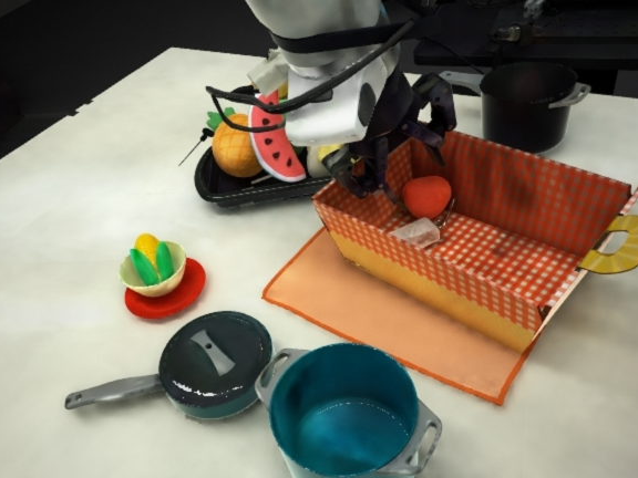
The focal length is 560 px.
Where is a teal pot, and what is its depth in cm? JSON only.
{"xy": [360, 401], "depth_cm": 50.9}
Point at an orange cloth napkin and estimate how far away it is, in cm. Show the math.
Position in the image: (312, 270)
Edges: (287, 262), (522, 365)
Span in pixels = √((522 - 287)² + (365 - 262)²) = 257 px
Real span ≈ 27.7 cm
Distance from the camera = focal length · real span / span in pixels = 560 · 27.7 / 257 = 60.4 cm
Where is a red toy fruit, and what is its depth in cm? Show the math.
Position in the image: (434, 197)
Edges: (403, 197), (450, 197)
Span in pixels = 450 - 403 = 47 px
Real span ≈ 5.3 cm
Distance from the camera = focal length · real span / span in pixels = 560 · 5.3 / 47 = 63.1 cm
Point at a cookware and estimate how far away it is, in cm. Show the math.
Position in the image: (201, 377)
Edges: (174, 399), (255, 318)
Span in pixels = √((255 - 174)² + (399 - 318)²) = 115 px
Real span ≈ 11.0 cm
Distance from the camera = focal length · real span / span in pixels = 560 · 11.0 / 115 = 53.6 cm
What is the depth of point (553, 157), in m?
0.72
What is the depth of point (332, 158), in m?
0.54
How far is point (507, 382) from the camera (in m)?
0.49
